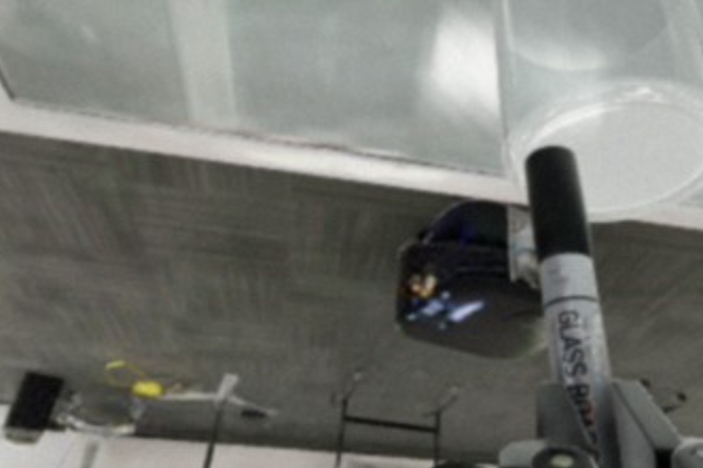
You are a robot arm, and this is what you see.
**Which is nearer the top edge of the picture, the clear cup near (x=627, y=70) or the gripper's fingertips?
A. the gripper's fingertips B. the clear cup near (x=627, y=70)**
B

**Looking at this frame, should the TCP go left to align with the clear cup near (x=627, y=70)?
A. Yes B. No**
B

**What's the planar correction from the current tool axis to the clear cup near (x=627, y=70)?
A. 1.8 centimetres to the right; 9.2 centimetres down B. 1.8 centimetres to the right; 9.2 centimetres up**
B

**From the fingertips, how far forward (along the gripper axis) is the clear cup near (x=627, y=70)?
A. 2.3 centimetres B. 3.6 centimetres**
B

